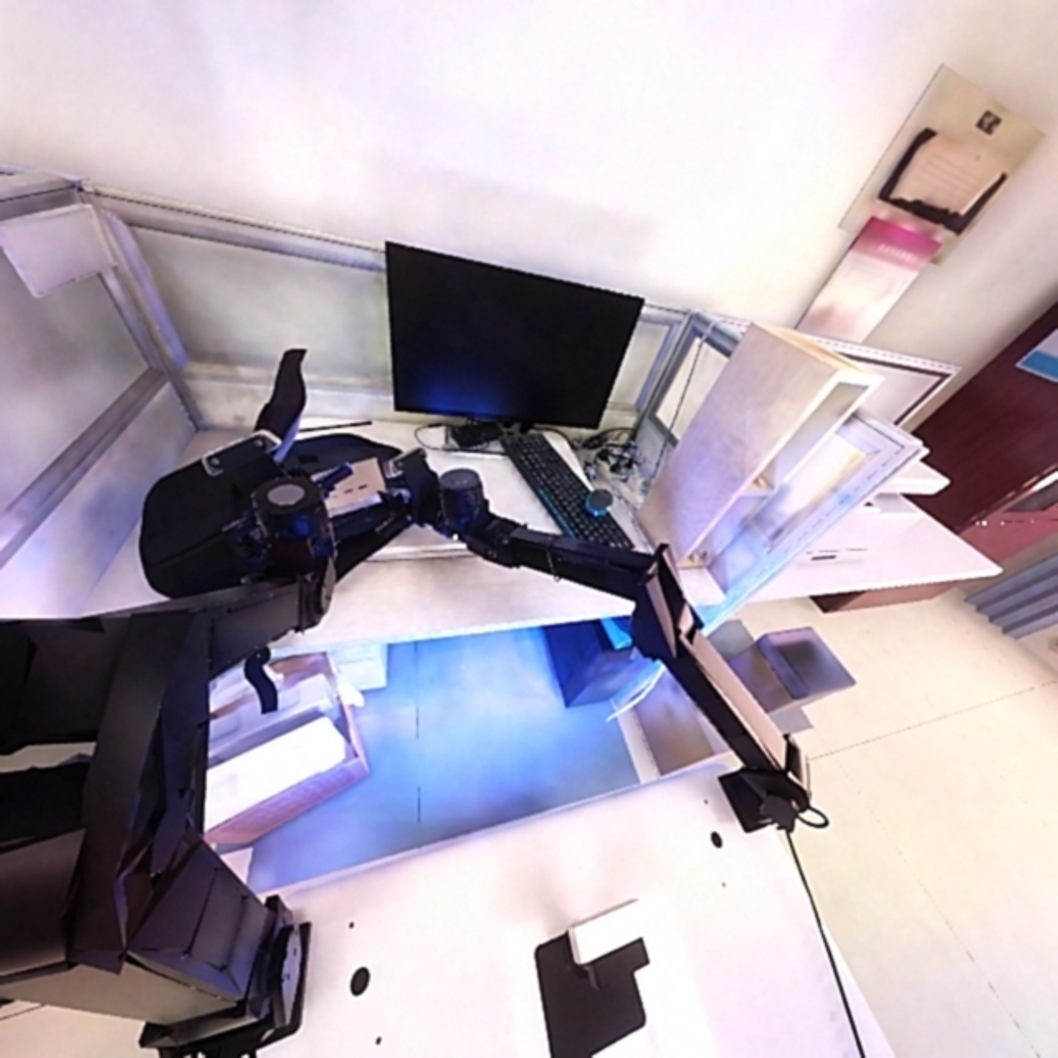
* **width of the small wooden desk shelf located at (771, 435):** 23.3 cm
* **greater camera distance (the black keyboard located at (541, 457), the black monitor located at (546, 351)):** the black keyboard
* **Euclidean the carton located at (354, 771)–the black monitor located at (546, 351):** 121.4 cm
